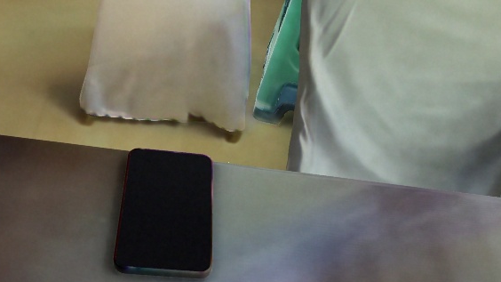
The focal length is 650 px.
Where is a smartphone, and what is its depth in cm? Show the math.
Position in the image: (154, 206)
Endpoints: (120, 209), (212, 217)
Apparent size = sqrt((212 - 120)**2 + (217 - 209)**2) = 92 px
True size ~ 9.0 cm
Distance = focal length * true size / apparent size = 650 * 9.0 / 92 = 63.6 cm
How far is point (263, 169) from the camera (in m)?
0.718
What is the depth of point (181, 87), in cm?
179.0
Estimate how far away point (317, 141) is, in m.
1.090
